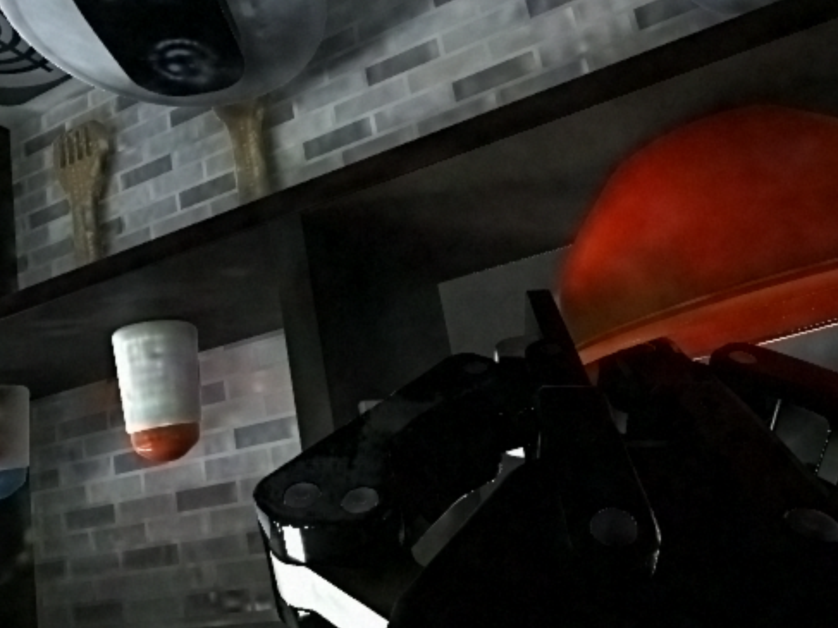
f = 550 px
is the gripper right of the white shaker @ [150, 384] Yes.
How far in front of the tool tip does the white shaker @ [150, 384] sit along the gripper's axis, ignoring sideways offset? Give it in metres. 0.046 m.
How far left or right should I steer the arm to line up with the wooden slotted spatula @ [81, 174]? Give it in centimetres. 27.5 cm to the left.
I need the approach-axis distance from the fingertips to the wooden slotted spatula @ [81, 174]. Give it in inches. 8.6 in.
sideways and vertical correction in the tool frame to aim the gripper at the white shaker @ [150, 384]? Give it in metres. 0.159 m to the left and 0.051 m down.
